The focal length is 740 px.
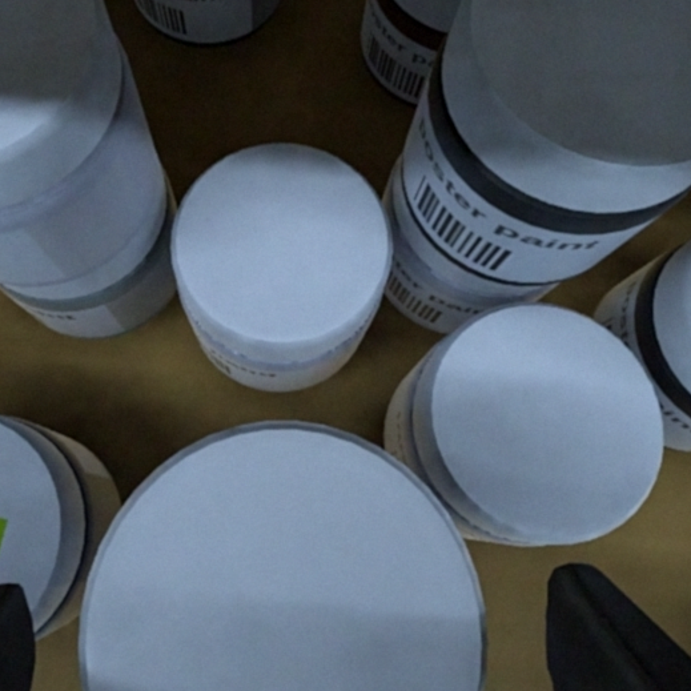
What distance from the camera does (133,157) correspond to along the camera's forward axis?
0.411 ft

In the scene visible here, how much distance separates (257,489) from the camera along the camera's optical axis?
8.8 centimetres

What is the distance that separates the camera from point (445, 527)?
0.090 metres

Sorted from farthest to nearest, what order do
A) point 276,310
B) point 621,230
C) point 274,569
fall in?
1. point 276,310
2. point 621,230
3. point 274,569

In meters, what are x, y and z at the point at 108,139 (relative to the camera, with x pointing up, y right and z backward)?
(0.033, -0.038, -0.113)

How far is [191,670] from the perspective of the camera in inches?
3.28

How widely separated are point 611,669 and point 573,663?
12 mm

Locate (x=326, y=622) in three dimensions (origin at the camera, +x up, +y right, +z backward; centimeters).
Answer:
(-3.0, -0.3, -8.6)

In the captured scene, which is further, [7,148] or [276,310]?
[276,310]

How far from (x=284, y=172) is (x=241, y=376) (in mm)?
53

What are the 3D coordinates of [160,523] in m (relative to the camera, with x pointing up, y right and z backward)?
(-0.020, -0.022, -0.086)

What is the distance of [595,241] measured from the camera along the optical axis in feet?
0.414

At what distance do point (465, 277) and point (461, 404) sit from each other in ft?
0.098

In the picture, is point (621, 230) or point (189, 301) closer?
point (621, 230)

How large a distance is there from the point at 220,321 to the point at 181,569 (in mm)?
68

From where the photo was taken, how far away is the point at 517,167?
0.362ft

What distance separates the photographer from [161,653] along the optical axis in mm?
83

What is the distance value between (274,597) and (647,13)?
0.315 ft

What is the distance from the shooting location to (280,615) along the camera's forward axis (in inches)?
3.37

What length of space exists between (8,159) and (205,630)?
2.60 inches

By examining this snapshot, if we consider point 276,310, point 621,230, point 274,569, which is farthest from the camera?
point 276,310

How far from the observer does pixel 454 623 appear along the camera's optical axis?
0.087 m

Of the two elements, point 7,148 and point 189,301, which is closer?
point 7,148
